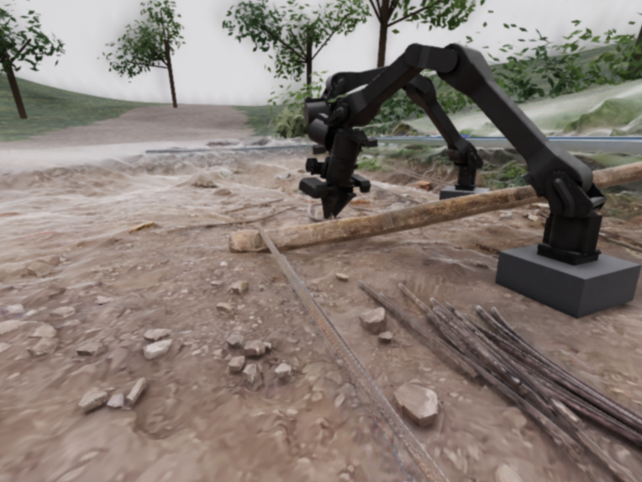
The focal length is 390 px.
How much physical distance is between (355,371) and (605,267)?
0.441 meters

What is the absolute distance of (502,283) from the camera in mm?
624

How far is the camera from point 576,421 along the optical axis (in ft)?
1.000

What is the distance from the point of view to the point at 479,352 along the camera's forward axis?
0.423 meters

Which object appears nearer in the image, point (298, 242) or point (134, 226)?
point (298, 242)

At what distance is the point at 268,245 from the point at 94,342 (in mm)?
300

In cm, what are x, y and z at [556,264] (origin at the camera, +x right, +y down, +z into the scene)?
(34.7, 3.5, 55.9)

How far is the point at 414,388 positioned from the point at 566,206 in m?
0.360

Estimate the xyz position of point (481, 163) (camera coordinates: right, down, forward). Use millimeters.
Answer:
(514, -247, 1239)

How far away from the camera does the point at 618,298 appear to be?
0.553m

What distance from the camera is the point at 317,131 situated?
2.966 ft

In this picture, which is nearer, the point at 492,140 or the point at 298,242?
the point at 298,242

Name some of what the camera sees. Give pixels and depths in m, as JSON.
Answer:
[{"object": "long brown rod", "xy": [409, 441], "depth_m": 0.254}, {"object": "long thin rod", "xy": [639, 250], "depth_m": 0.785}, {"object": "wooden pole", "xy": [342, 234], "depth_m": 0.817}, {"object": "pinkish-brown stone", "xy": [408, 397], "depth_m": 0.362}]

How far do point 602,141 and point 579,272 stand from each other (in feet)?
3.235

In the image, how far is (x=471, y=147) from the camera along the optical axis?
1225mm

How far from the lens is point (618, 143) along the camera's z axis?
1.191 meters

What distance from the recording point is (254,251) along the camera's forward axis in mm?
783

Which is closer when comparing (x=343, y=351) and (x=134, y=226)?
(x=343, y=351)
